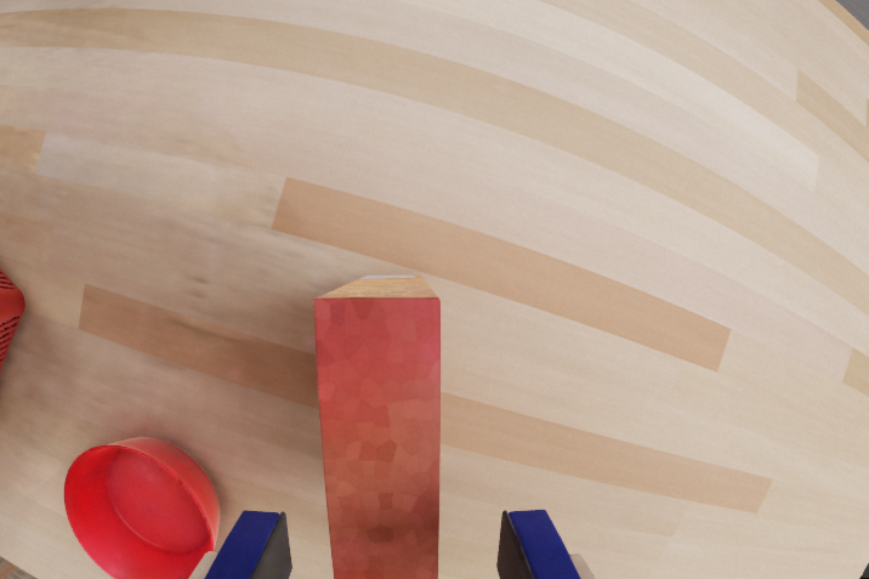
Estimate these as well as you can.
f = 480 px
What's the z-distance of the red bowl at (x=146, y=522) from the camera? Use cm. Just the number.
31.4
Robot self-check: advance 12 cm in gripper direction; still short of the surface at (x=283, y=243)? Write 1 for yes and 0 for no.
1
Is the surface at (x=266, y=30) less than 14 cm from the gripper's fingertips? Write 1 for yes and 0 for no.
0
What's the left-right, up-down, front-back correction to get the jaws on the surface at (x=657, y=191)? Use cm.
right by 17.0; up by 12.2; forward by 18.2
Give the vertical distance between the gripper's pointing direction and the surface at (x=283, y=243) in the hand-mounted camera view. Use cm.
up by 8.2
Do we move right or left to line up with the red bowl at (x=146, y=522)?
left
